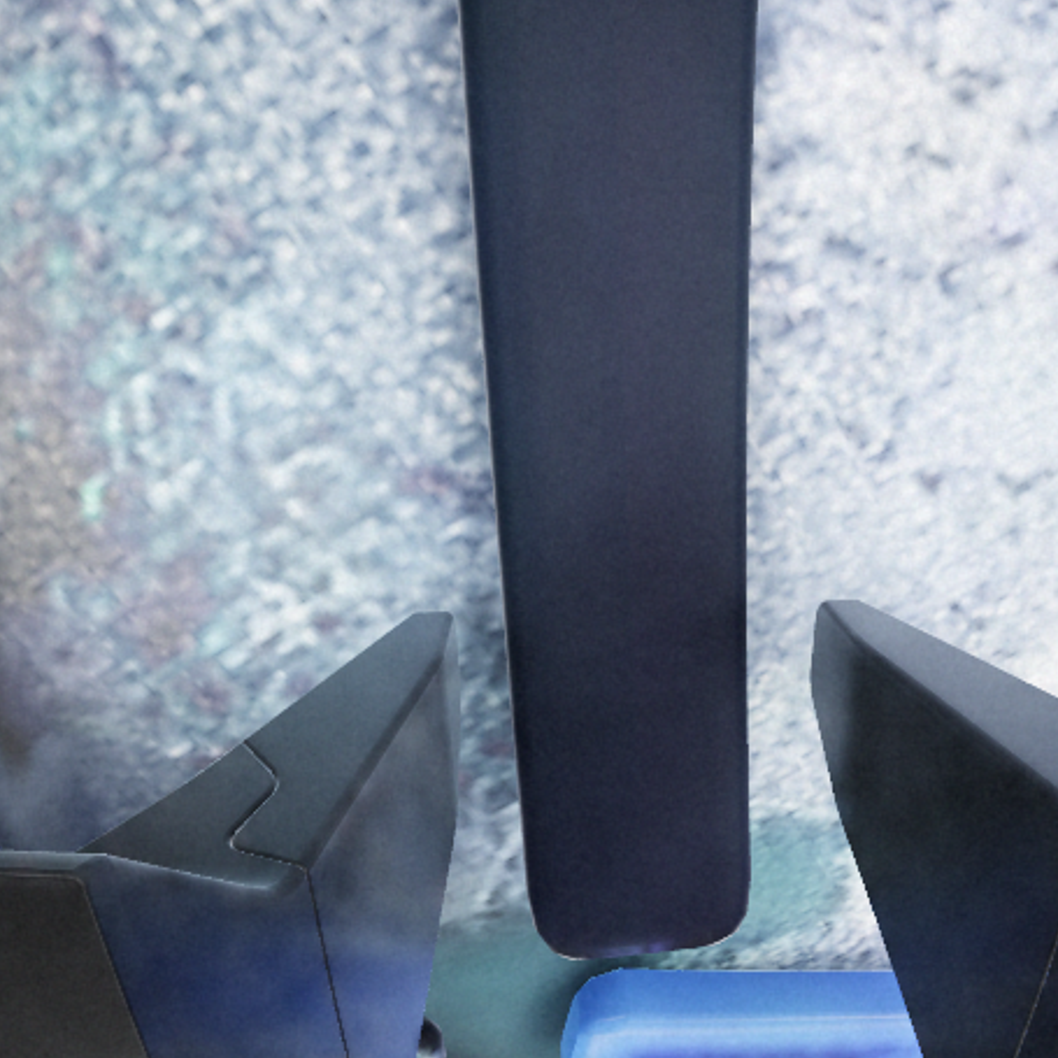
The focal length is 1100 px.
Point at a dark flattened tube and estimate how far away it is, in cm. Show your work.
Position in the image: (622, 291)
Endpoints: (472, 231), (750, 231)
Apparent size = 750 - 472 = 278 px
True size ~ 2.5 cm
Distance = focal length * true size / apparent size = 1100 * 2.5 / 278 = 9.9 cm
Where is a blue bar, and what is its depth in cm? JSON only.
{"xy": [847, 1047], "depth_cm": 15.7}
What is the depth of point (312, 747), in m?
0.074
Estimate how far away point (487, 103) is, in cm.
8.6
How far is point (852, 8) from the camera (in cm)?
9.2
